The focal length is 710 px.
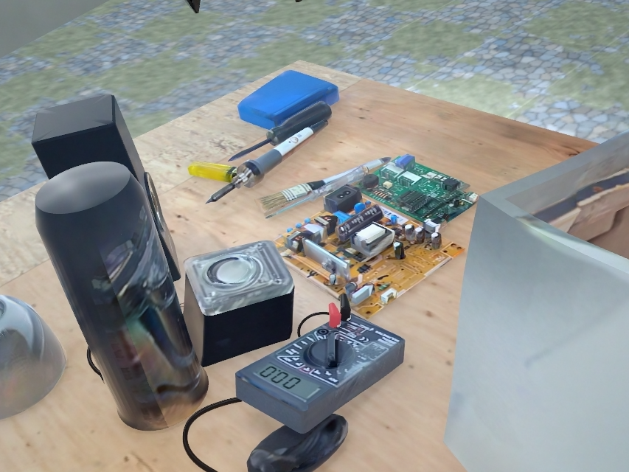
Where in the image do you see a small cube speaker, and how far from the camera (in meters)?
[227,291], 0.554 meters

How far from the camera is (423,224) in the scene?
685 millimetres

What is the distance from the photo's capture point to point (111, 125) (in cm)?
58.1

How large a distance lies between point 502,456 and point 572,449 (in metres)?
0.06

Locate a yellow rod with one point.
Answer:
(208, 172)

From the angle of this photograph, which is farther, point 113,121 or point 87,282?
point 113,121

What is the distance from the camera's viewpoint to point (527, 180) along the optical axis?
0.33 metres

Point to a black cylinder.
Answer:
[118, 321]

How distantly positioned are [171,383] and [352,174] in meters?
0.34

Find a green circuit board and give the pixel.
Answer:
(445, 192)

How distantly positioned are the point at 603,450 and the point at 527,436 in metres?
0.05

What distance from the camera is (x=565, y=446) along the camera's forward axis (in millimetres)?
330

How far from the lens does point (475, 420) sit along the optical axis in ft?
1.30

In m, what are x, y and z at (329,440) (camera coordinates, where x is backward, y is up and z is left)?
(-0.482, -0.140, -0.010)

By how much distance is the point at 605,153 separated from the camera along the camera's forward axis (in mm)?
337

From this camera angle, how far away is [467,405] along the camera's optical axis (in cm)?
39.8

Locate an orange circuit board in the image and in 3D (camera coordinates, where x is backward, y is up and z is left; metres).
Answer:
(370, 251), at (-0.660, -0.014, -0.052)

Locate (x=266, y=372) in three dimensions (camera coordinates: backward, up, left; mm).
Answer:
(-501, -97, 34)

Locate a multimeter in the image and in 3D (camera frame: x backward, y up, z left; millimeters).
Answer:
[282,377], at (-497, -99, 22)

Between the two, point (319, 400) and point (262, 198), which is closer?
point (319, 400)

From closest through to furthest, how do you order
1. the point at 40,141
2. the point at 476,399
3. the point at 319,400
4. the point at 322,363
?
1. the point at 476,399
2. the point at 319,400
3. the point at 322,363
4. the point at 40,141

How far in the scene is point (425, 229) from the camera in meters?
0.69

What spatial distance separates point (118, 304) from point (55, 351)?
16.8cm
